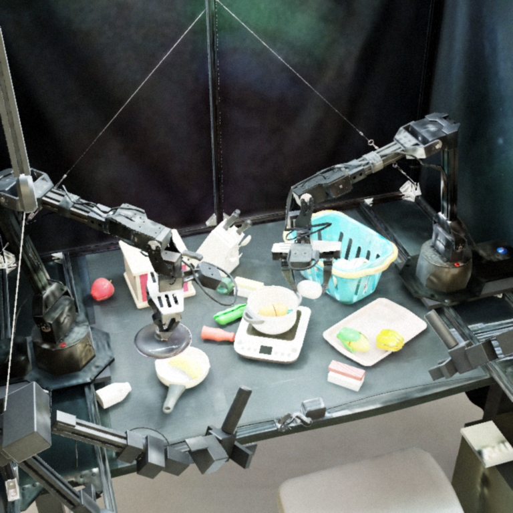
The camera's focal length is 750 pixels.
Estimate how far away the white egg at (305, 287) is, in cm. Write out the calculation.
Real size ~ 5.9 cm
Opposite edges: (296, 285), (321, 292)
Size in pixels = sqrt((321 - 296)**2 + (292 - 285)**2) = 26 px
Distance from the camera = focal length * real size / size in pixels = 750 * 5.9 / 26 = 170.2 cm
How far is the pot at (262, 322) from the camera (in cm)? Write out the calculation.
Real size ~ 11.7 cm
Opposite edges: (247, 301), (296, 317)
Size in pixels = sqrt((296 - 247)**2 + (317 - 301)**2) = 52 px
Distance from the camera = focal length * real size / size in pixels = 750 * 11.7 / 52 = 168.8 cm
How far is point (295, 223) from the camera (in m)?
1.58
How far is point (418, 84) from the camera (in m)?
2.07
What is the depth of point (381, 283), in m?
1.91
